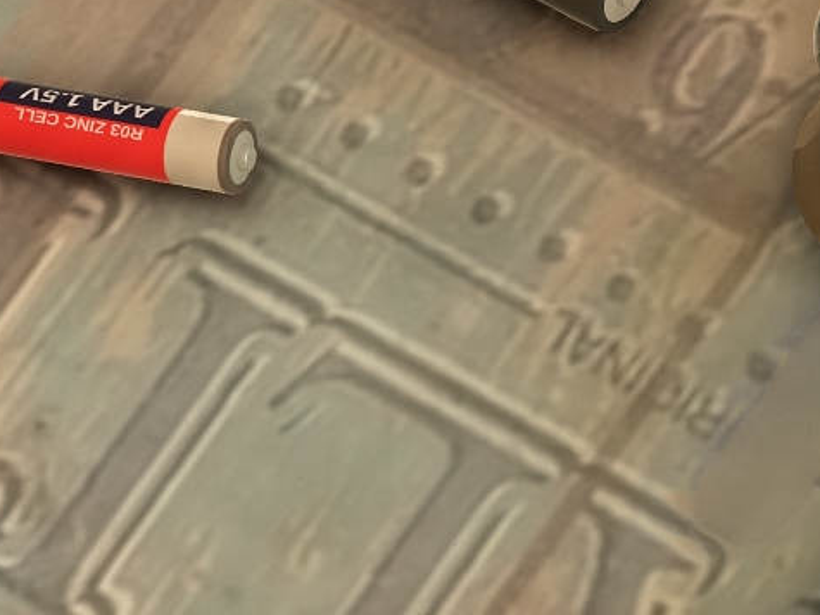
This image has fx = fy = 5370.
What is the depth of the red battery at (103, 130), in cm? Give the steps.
Physical size ≈ 1.0 cm
Endpoints: (97, 170), (109, 97)
Apparent size = √((109 − 97)² + (170 − 97)²) = 74 px
Distance from the camera = focal length × physical size / apparent size = 5370 × 1.0 / 74 = 72.6 cm
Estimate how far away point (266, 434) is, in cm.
71.1
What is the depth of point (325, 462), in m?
0.706
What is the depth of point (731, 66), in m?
0.713
